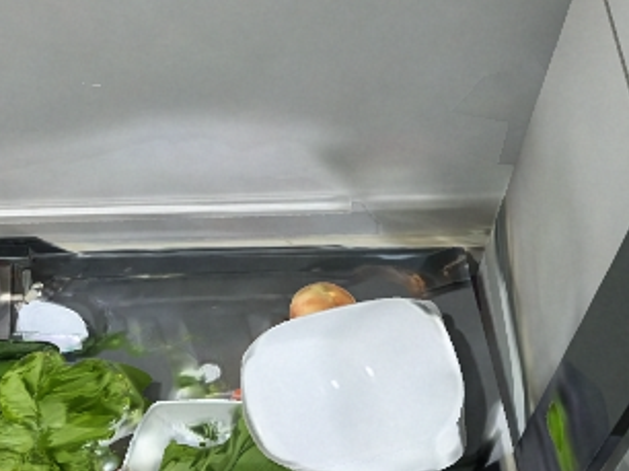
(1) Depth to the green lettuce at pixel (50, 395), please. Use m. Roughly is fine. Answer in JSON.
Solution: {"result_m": 1.3}
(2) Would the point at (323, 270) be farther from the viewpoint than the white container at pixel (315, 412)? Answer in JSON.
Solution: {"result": true}
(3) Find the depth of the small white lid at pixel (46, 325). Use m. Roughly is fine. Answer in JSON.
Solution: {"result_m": 1.4}
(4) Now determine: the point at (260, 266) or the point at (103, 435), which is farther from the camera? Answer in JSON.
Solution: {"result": "point at (260, 266)"}
